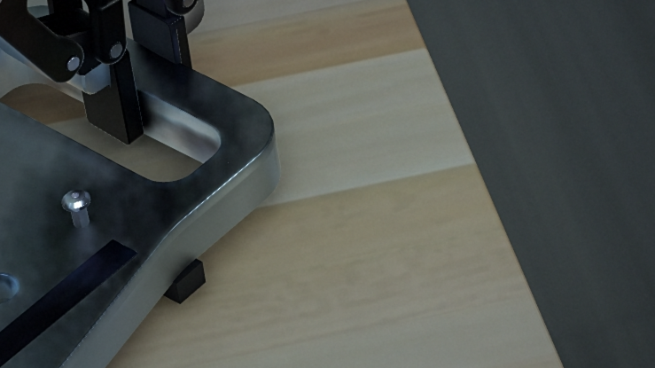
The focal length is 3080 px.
the surface at (446, 350) depth (from camera) = 37.8 inches
the surface at (534, 77) depth estimate = 88.8 inches
the surface at (604, 174) camera depth = 85.3 inches
